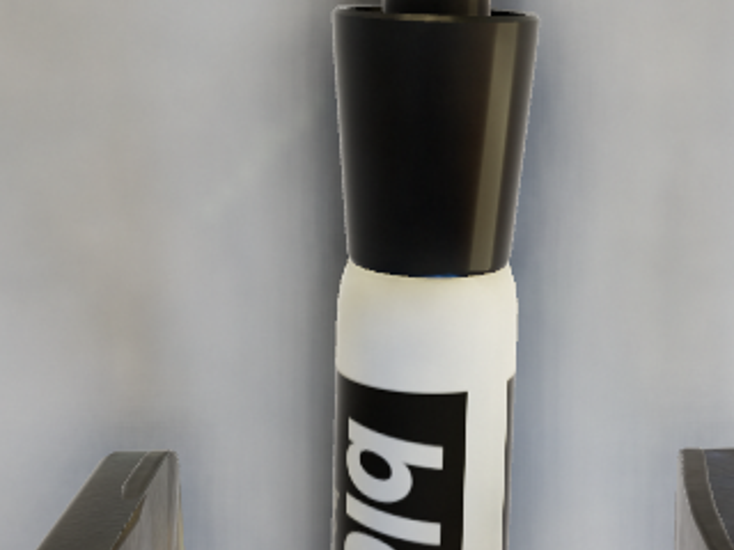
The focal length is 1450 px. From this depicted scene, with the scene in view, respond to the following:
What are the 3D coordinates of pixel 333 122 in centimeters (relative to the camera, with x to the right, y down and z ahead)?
(-0.3, -1.5, 14.5)

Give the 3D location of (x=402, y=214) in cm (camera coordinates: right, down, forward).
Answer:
(0.3, -0.5, 12.9)

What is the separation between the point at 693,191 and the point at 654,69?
0.013 metres

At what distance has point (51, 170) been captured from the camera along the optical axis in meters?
0.147

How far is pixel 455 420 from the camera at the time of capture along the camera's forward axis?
13.3 centimetres

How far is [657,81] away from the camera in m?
0.143

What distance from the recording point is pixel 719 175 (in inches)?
5.68

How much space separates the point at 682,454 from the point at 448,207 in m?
0.033

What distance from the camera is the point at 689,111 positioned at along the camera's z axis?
0.143m

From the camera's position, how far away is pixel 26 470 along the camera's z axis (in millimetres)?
154

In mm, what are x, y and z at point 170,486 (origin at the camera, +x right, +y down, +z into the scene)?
(-19, 20, 140)

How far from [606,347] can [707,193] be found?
1.9 cm

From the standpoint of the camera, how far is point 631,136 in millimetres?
144

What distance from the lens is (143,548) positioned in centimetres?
12.7

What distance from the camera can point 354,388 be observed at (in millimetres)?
135
